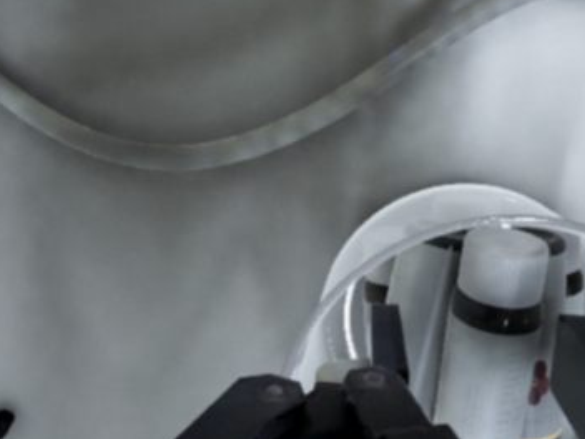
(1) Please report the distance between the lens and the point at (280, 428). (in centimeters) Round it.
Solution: Around 11 centimeters
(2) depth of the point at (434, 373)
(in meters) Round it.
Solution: Around 0.18 meters
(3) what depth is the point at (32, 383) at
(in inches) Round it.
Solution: Around 10 inches
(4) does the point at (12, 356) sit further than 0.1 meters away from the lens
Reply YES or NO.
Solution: YES
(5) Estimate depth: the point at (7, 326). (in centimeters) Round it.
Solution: Around 24 centimeters
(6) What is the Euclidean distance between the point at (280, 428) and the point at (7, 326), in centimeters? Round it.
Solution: Around 17 centimeters
